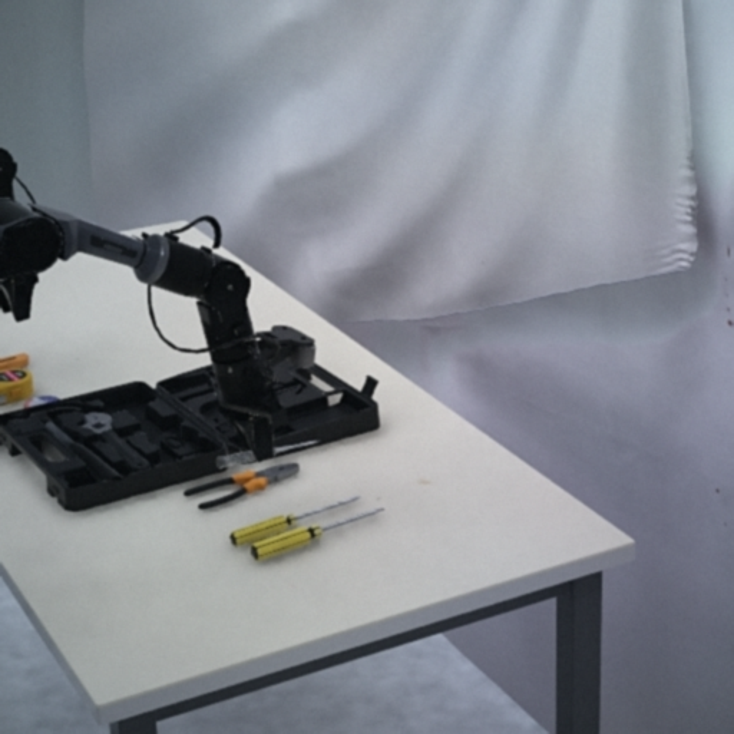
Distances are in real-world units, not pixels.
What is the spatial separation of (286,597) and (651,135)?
788 millimetres

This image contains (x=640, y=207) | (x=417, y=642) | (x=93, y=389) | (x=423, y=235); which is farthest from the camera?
(x=417, y=642)

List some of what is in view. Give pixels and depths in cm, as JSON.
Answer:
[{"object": "yellow screwdriver", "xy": [247, 532], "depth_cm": 206.2}, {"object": "pliers", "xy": [248, 479], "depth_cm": 221.0}, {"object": "adjustable wrench", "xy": [108, 435], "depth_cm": 230.4}]

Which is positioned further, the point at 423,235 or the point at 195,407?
the point at 423,235

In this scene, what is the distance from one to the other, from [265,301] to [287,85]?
574mm

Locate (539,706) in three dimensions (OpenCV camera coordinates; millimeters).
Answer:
(288, 564, 2980)

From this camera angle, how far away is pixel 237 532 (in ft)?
6.75

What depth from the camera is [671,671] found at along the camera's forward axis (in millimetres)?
2596

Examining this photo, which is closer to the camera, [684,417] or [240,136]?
[684,417]

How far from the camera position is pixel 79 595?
1972mm

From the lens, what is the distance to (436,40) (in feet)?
8.92

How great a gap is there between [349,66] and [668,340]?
849 millimetres

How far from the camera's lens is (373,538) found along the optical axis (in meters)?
2.07

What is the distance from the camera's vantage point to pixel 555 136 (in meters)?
2.49

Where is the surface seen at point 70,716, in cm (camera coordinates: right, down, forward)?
(-51.3, 60.5, 310.5)

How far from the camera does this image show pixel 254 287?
288.5cm

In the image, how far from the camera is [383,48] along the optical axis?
2.88 m

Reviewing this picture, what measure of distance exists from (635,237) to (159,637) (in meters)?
0.88
